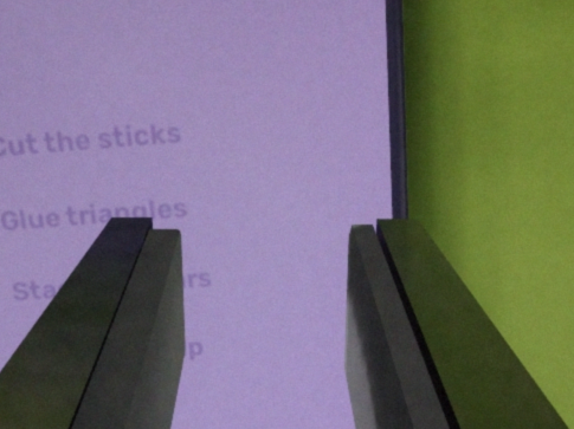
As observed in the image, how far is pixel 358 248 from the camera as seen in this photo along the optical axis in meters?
0.067

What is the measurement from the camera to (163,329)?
6.0 cm

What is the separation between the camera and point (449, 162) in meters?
0.126

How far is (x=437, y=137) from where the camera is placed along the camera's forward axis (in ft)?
0.410

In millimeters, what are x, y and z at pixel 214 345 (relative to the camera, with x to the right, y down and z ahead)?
(-12, 21, 120)

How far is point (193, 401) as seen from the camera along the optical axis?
0.400 feet

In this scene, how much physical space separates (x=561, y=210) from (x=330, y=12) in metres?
0.053

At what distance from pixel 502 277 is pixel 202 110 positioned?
6.0 cm

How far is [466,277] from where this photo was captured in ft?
0.429

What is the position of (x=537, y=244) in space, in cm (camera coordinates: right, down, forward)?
(4.3, 0.5, 13.0)

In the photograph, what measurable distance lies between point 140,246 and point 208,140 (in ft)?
0.156

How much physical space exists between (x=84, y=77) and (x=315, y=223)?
0.041 m

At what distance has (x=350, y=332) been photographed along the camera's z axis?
7.2 cm

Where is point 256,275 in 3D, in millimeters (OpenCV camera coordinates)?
(-5, 10, 118)

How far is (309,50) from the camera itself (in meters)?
0.110

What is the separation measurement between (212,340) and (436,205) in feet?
0.144

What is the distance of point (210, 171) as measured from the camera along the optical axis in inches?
4.46

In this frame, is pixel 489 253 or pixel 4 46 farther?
pixel 489 253

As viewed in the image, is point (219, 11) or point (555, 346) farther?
point (555, 346)

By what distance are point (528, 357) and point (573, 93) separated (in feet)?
0.152
